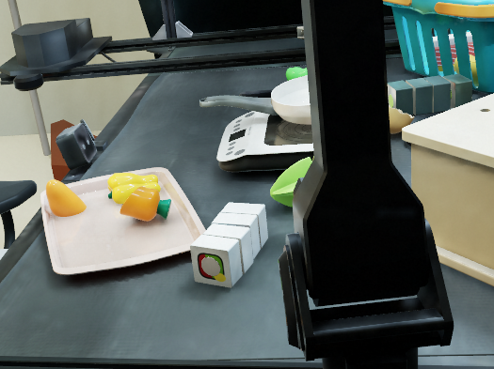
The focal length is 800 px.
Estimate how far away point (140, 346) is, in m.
0.621
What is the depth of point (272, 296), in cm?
66.2
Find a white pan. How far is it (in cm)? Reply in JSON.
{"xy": [284, 106], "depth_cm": 91.1}
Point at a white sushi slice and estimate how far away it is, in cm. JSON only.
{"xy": [223, 232], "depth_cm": 69.9}
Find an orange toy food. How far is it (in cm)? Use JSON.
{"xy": [145, 208], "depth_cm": 80.2}
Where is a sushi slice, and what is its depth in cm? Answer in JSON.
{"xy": [426, 90], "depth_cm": 98.8}
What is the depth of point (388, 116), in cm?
44.4
